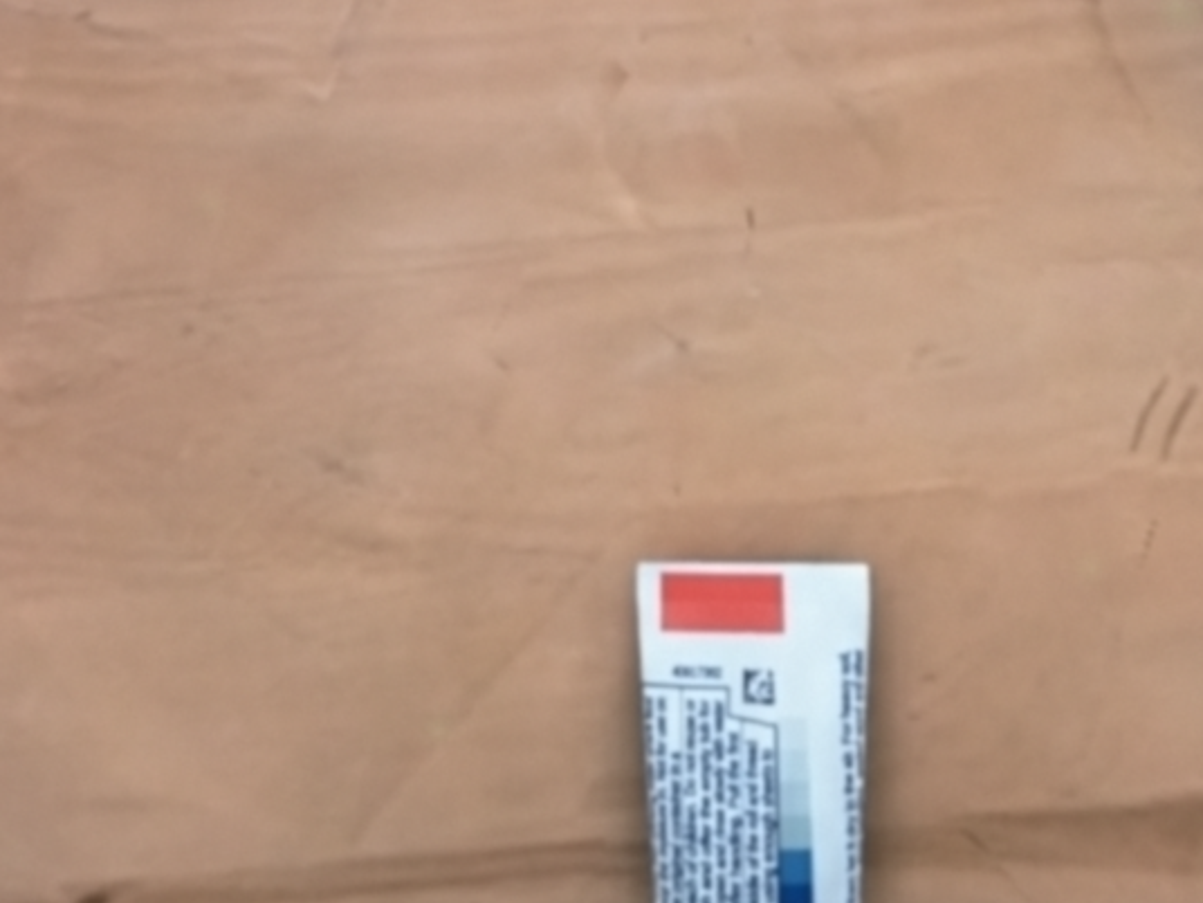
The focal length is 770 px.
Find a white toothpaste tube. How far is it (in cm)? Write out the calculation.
Pixel: (739, 883)
Opposite edges: (651, 838), (861, 838)
Size in the image = 861 − 651 = 210 px
Physical size ≈ 2.9 cm
Depth = focal length × physical size / size in the image = 770 × 2.9 / 210 = 10.6 cm
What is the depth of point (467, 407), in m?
0.12
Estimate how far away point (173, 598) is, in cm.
11.9
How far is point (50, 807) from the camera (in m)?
0.12
